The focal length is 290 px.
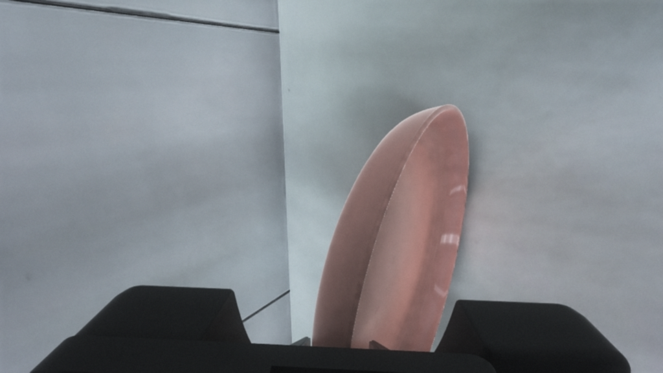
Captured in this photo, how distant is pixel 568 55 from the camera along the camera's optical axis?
7.12 inches

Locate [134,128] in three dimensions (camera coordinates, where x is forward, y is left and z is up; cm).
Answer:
(27.3, 18.8, 5.5)

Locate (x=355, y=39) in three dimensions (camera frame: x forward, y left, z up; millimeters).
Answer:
(283, -24, 145)

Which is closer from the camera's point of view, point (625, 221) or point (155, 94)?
point (625, 221)

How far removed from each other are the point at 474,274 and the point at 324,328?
209 mm

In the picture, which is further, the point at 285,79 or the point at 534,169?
the point at 285,79

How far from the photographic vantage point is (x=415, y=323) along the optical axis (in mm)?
243

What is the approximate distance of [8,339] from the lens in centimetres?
24.7

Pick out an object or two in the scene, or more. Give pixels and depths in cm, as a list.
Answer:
- pink plate (427,168): 21.6 cm

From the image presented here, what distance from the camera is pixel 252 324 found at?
46.3cm

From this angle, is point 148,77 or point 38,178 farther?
point 148,77

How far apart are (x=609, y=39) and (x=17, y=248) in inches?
17.63

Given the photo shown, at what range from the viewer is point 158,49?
0.270 meters

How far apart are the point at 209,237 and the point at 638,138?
1.306 feet

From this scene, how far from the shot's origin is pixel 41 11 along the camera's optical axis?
8.33 inches

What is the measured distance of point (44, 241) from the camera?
0.247 metres

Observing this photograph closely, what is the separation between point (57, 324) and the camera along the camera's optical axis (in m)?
0.270

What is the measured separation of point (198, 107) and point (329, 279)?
278 mm
